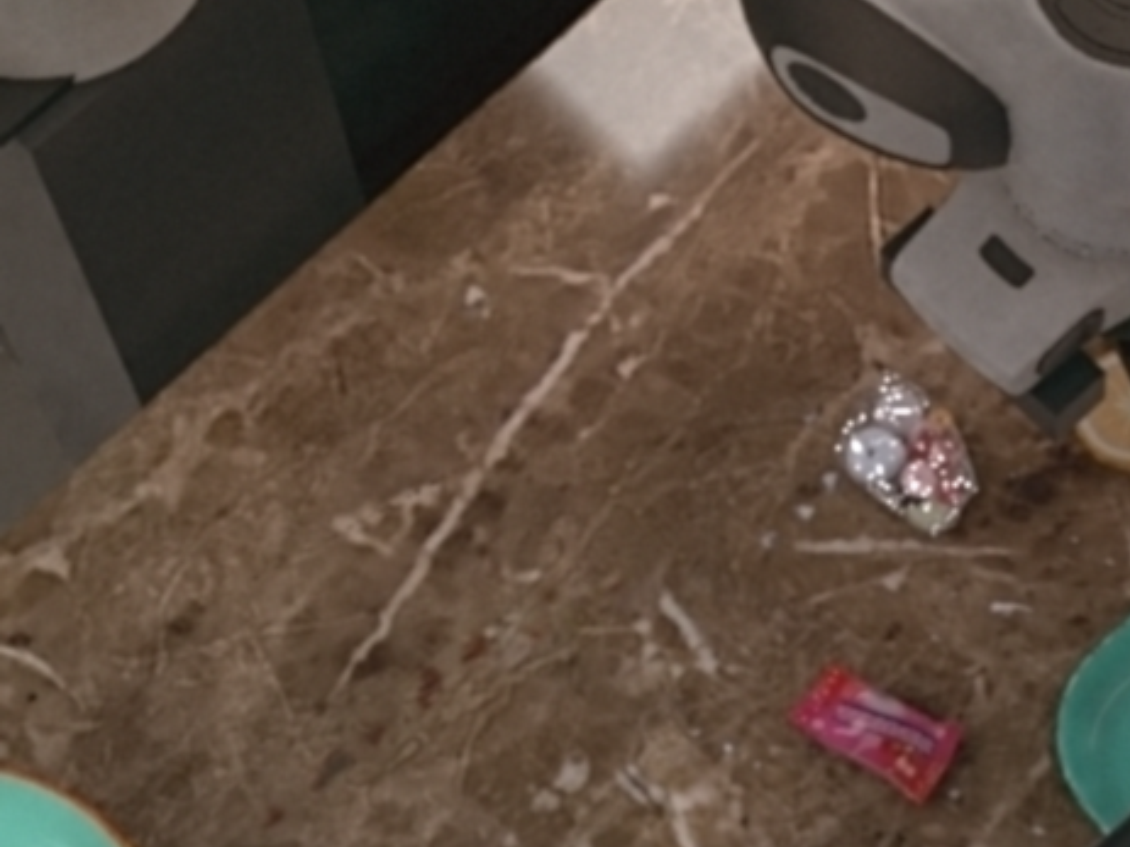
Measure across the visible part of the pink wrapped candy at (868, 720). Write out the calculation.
Actual size ≈ 6.2 cm
Endpoints: (815, 688), (946, 768)
Apparent size = √((946 - 815)² + (768 - 688)²) = 153 px
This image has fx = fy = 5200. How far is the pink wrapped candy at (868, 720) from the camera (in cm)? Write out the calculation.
Depth = focal length × actual size / apparent size = 5200 × 6.2 / 153 = 210.7 cm
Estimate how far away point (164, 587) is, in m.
2.06
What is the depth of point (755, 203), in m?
2.11
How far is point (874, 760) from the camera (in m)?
2.02
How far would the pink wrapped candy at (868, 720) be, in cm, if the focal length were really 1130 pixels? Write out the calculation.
Depth = focal length × actual size / apparent size = 1130 × 6.2 / 153 = 45.8 cm
